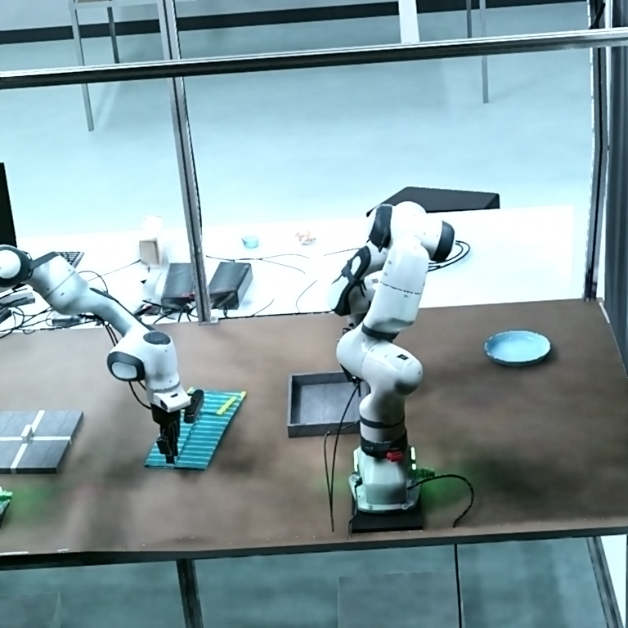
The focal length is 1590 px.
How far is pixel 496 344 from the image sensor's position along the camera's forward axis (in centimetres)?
464.4

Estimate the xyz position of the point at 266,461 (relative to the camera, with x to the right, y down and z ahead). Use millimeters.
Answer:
(-124, 388, 4176)

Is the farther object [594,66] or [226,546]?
[594,66]

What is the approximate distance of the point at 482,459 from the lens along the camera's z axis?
410.3 centimetres

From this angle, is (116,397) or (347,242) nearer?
(116,397)

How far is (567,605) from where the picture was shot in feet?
15.38

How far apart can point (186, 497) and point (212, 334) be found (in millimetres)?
893

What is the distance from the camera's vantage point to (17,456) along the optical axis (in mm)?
4260

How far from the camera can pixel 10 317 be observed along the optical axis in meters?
5.08

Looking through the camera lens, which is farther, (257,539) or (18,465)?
(18,465)

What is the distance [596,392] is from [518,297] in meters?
0.64

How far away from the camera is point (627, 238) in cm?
438.6

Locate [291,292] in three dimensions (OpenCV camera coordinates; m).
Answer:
(-0.072, -0.069, 5.083)

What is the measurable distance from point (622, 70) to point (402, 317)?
1.05 meters

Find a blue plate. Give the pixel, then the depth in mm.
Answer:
[510, 346], 4627 mm

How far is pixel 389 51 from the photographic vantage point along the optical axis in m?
3.29

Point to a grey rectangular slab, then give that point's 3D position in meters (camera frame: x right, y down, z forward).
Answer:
(41, 450), at (-0.734, 0.367, 4.281)

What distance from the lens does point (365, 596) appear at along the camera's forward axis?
464.1 centimetres

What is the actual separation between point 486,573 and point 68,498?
1.43m
